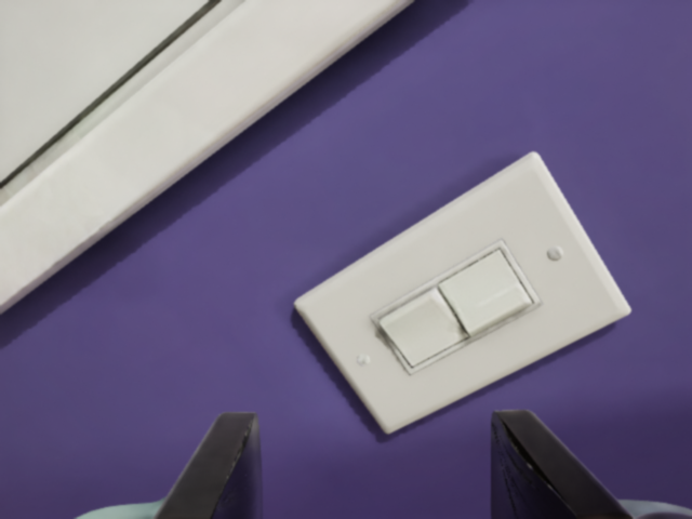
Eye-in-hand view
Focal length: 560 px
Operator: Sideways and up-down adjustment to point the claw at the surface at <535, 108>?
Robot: Roughly 72 millimeters right and 88 millimeters up.
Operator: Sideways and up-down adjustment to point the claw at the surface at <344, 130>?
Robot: Roughly 6 millimeters left and 81 millimeters up.
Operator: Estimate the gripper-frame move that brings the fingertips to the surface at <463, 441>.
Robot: It's 52 millimeters right, 66 millimeters down and 172 millimeters forward.
